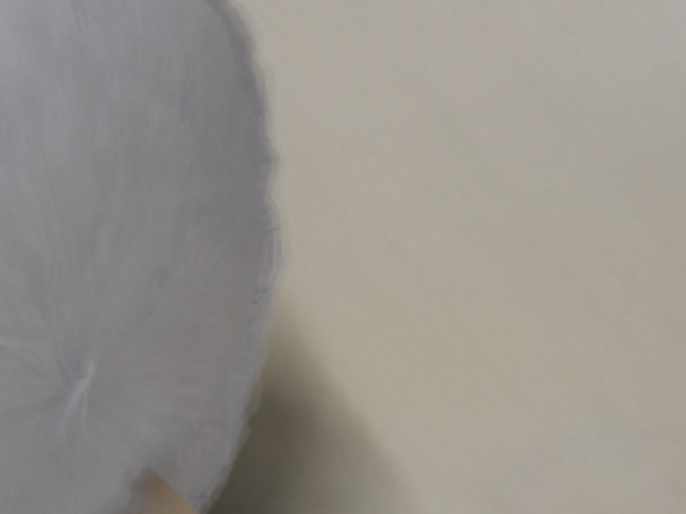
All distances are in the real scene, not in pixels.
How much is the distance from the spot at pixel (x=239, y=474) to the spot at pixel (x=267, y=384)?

1.7 cm

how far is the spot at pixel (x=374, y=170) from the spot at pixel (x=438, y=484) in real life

6.7 cm

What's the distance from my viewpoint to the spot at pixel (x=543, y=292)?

56.2 cm

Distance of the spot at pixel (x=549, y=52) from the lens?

60.4 cm

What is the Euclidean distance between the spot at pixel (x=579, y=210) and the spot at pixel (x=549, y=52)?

3.7 cm

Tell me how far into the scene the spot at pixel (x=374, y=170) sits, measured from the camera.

59.2 cm

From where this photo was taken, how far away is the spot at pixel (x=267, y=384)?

56.1 cm

